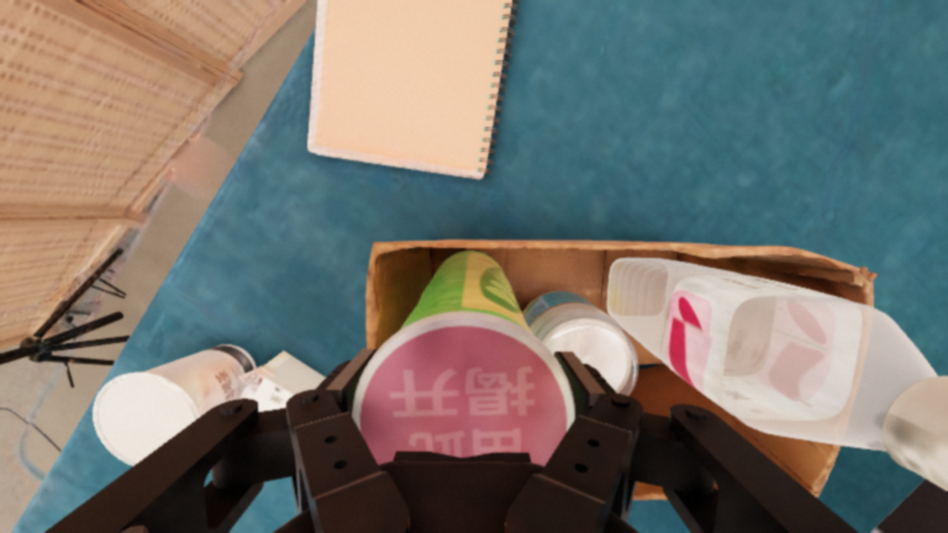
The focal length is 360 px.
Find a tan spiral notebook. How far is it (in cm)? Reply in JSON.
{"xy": [451, 57], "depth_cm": 28.4}
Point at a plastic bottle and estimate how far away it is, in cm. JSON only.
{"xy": [796, 360], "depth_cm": 13.2}
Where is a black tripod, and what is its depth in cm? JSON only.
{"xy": [29, 344], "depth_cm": 78.0}
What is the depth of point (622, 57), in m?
0.291
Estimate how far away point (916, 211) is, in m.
0.307
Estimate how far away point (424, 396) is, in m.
0.109
